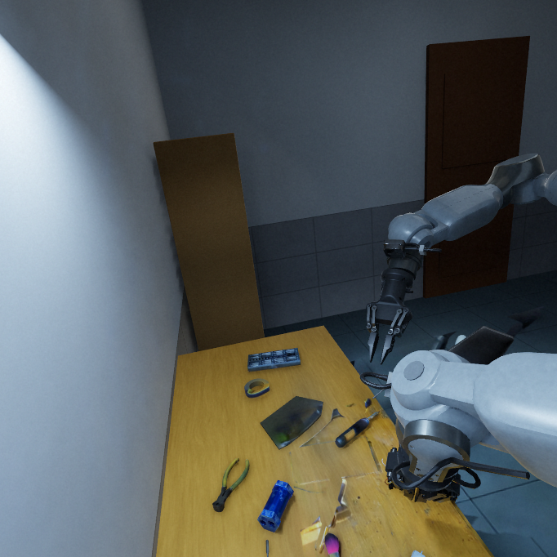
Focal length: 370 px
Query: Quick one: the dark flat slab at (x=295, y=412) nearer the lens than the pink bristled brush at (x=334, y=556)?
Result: no
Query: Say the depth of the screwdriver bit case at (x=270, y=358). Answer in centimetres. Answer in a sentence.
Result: The screwdriver bit case at (x=270, y=358) appears at a camera distance of 104.9 centimetres.
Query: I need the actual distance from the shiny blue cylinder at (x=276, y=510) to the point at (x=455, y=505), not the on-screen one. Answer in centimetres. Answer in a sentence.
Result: The actual distance between the shiny blue cylinder at (x=276, y=510) and the point at (x=455, y=505) is close to 30.4 centimetres.
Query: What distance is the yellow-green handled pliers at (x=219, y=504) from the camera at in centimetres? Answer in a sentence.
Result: The yellow-green handled pliers at (x=219, y=504) is at a depth of 63.7 centimetres.
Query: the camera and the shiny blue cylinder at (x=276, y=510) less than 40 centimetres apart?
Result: no
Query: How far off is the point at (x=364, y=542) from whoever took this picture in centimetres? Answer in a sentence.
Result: The camera is separated from the point at (x=364, y=542) by 56.2 centimetres.
